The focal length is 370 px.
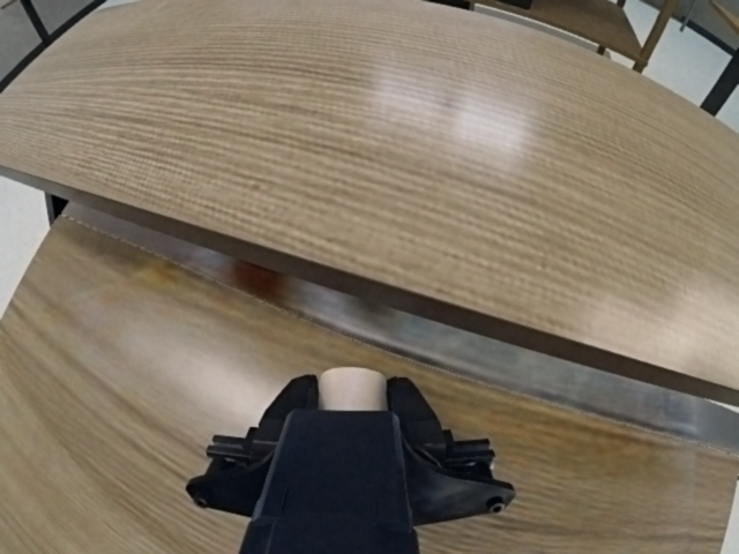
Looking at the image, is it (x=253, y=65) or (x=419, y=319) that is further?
(x=419, y=319)

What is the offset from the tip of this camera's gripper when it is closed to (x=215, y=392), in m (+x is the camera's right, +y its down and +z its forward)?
(-0.084, 0.015, 0.041)

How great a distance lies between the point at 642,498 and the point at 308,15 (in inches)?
13.29

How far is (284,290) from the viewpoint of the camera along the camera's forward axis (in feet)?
0.73

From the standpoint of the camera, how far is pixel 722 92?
3.020ft

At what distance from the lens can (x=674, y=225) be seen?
9.1 centimetres

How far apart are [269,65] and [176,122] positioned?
0.04m

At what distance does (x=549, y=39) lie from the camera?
137 millimetres

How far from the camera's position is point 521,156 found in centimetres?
10.1

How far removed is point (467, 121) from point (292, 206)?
6.1 cm

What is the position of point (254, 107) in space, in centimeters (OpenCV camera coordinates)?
(-3.9, -5.7, 11.1)

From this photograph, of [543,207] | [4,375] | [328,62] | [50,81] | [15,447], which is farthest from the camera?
[4,375]

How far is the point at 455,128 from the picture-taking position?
10.5 centimetres

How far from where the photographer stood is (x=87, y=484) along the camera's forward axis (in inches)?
6.55

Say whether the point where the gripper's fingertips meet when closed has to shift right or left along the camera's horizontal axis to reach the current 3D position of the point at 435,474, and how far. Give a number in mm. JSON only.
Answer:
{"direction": "right", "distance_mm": 26}

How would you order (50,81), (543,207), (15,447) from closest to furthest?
1. (543,207)
2. (50,81)
3. (15,447)

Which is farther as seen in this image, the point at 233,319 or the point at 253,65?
the point at 233,319

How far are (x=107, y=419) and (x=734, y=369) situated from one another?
314 mm

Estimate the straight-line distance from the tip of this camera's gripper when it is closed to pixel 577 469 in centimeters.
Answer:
14.6

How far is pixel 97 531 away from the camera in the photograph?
0.501 feet

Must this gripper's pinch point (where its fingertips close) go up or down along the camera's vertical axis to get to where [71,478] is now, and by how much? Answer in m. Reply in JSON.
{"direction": "down", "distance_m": 0.085}

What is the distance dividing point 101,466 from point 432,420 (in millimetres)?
218

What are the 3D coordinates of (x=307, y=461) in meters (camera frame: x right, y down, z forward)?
(-0.013, 0.038, 0.069)

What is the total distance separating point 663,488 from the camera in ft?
0.53

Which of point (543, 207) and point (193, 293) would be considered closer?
point (543, 207)

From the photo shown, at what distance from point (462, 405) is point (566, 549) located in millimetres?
117

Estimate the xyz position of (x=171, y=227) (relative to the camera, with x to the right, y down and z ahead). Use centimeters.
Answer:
(-5.9, -1.5, 9.9)
